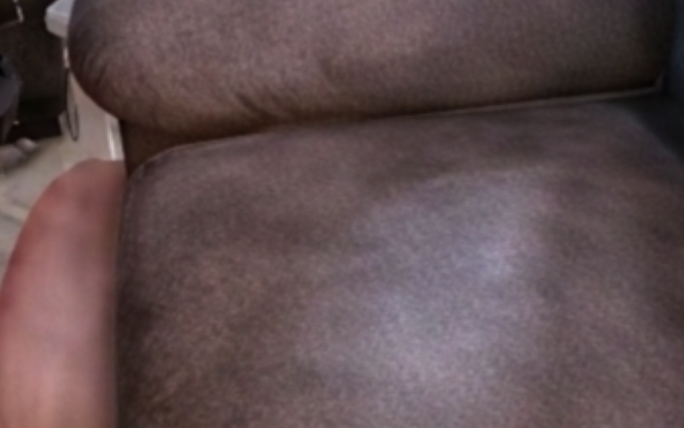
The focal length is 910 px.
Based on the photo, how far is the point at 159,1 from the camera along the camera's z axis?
81.0cm

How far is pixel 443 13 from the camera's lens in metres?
0.83

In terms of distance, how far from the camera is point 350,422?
55.7 centimetres

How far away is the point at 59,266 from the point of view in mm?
901

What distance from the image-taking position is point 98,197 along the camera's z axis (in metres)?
0.99

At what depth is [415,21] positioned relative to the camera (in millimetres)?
828

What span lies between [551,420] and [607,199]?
21.9 centimetres

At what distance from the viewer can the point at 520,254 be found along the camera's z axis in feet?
2.15

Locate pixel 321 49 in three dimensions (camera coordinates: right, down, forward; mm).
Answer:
(-20, -148, 814)

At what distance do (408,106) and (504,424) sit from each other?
376 mm

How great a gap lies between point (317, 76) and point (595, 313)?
32.9 centimetres

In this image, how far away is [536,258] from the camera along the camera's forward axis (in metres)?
0.65

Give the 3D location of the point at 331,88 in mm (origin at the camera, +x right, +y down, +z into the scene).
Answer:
(-11, -114, 821)

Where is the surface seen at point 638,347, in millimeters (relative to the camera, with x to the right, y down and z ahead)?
(177, 80, 592)

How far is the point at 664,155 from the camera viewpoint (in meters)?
0.77
